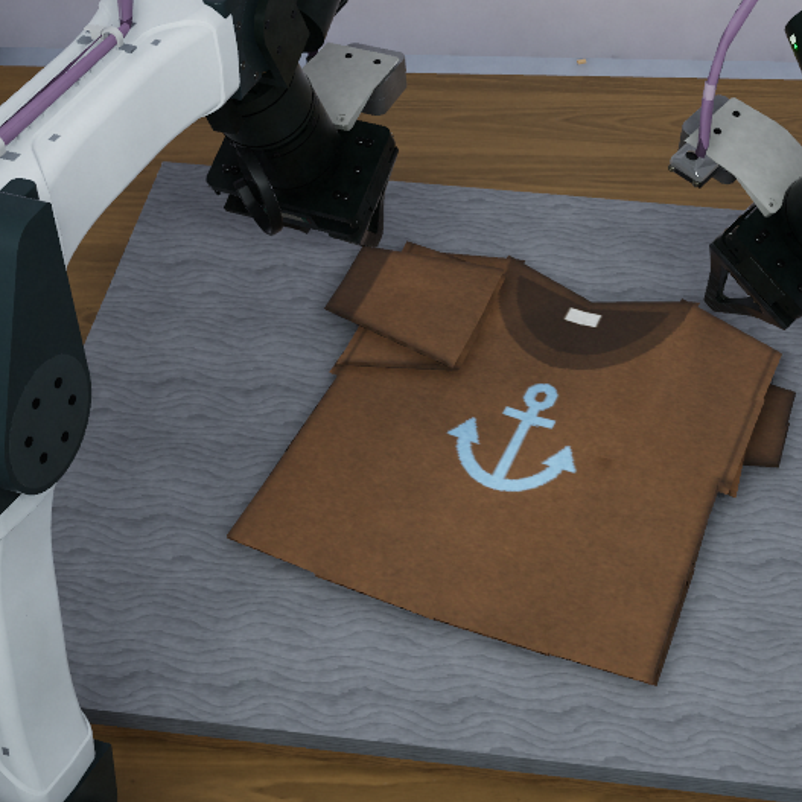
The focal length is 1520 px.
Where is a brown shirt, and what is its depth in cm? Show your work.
Location: (518, 516)
Opposite edges: (336, 376), (709, 515)
Span in pixels = √((709 − 336)² + (515 − 376)²) = 398 px
Real span ≈ 26.3 cm
Distance from the camera = focal length × real span ÷ span in pixels = 1520 × 26.3 ÷ 398 = 100.4 cm
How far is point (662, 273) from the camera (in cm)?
107.6
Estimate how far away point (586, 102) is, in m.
1.315
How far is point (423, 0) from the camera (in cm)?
133.0
